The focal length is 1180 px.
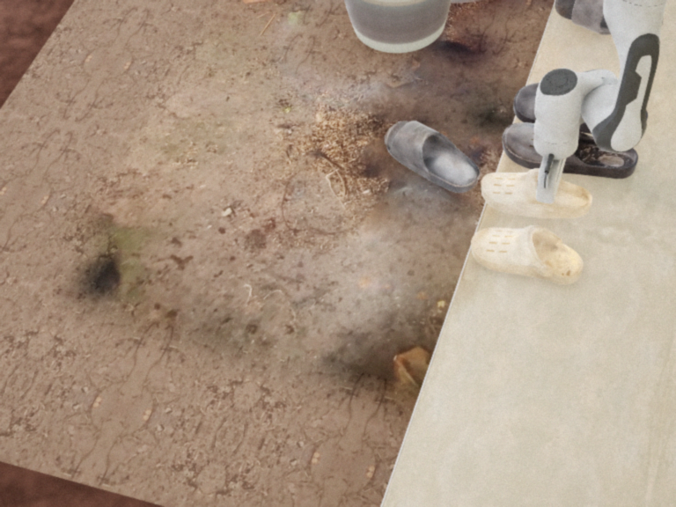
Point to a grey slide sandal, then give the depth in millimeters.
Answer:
(420,144), 2719 millimeters

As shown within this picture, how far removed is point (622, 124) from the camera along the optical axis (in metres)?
2.196

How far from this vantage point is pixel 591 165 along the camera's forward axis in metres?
2.524

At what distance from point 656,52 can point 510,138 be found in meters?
0.512

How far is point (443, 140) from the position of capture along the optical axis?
9.095 ft

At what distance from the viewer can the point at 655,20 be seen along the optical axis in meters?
2.098

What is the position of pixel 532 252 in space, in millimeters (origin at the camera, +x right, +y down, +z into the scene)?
(387, -3, 2344)

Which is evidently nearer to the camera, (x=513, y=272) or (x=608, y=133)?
(x=608, y=133)

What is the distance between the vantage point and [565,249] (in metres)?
2.397

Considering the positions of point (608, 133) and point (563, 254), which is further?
point (563, 254)

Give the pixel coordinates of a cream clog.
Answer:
(503, 249)

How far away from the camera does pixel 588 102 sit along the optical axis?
2257mm

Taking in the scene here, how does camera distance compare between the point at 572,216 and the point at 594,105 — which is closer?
the point at 594,105

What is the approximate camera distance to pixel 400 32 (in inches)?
116.44

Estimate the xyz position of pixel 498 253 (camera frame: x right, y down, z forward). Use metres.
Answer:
(0.325, 0.001, 2.377)

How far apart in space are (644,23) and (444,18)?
3.224 ft

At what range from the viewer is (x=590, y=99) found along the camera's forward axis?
2.255 meters

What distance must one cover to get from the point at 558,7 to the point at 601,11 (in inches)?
5.16

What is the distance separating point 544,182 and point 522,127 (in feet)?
0.993
